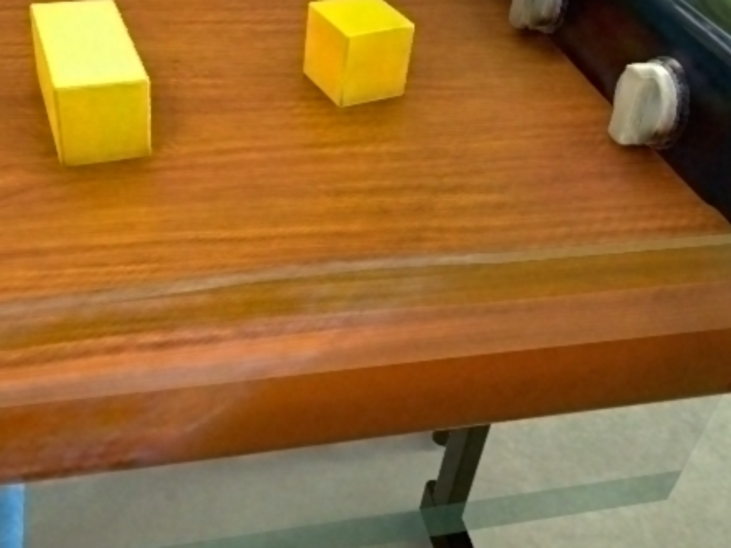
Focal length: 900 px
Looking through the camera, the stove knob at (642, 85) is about 12 inches away.
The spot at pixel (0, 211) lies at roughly 10 inches from the camera.
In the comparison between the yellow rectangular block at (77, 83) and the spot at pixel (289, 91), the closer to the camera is the yellow rectangular block at (77, 83).
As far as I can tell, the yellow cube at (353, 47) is 12 inches from the camera.
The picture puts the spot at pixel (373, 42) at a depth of 13 inches.
